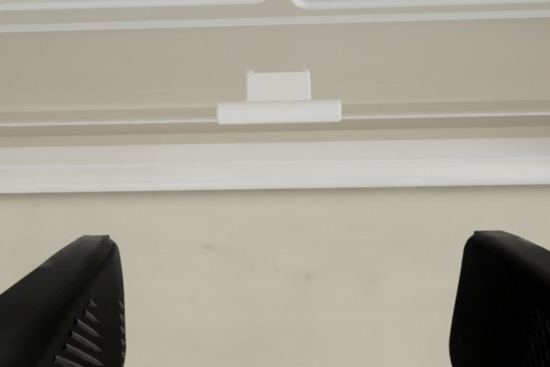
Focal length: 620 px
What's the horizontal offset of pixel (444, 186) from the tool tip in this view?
right: 7.6 centimetres
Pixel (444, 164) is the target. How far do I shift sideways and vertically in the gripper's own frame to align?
right: 7.3 centimetres / down: 4.0 centimetres
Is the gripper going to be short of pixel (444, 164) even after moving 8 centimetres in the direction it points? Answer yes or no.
yes
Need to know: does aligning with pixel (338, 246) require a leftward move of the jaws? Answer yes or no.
no
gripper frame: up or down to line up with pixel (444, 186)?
down
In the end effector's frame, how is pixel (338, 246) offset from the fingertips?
right: 3.2 centimetres / down: 7.0 centimetres / forward: 14.0 centimetres
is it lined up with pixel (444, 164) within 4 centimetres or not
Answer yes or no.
no
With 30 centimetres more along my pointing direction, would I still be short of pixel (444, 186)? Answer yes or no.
no
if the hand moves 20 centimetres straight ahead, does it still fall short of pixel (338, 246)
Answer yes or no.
no
